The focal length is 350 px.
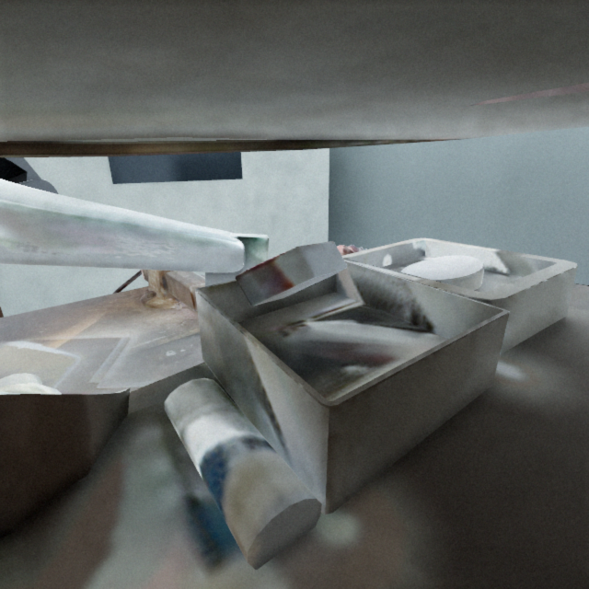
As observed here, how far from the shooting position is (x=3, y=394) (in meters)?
0.07

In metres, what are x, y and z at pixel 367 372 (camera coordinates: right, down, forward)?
(0.022, 0.023, 0.105)

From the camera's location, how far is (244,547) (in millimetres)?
62

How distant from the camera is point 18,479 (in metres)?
0.07

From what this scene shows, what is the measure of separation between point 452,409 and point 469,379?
0.033 ft

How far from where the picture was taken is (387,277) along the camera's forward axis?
5.59 inches

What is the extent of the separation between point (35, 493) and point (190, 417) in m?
0.04

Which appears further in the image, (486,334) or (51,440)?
(486,334)

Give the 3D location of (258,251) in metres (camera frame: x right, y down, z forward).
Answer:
(-0.031, -0.037, 0.304)

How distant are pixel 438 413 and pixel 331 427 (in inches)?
1.68

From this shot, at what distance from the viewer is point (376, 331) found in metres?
0.13

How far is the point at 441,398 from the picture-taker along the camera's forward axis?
0.09 metres

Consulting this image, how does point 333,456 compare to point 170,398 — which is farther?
point 170,398

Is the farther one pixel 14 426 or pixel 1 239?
pixel 1 239

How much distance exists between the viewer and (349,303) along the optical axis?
15.8 centimetres

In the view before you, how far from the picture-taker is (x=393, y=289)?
141 millimetres
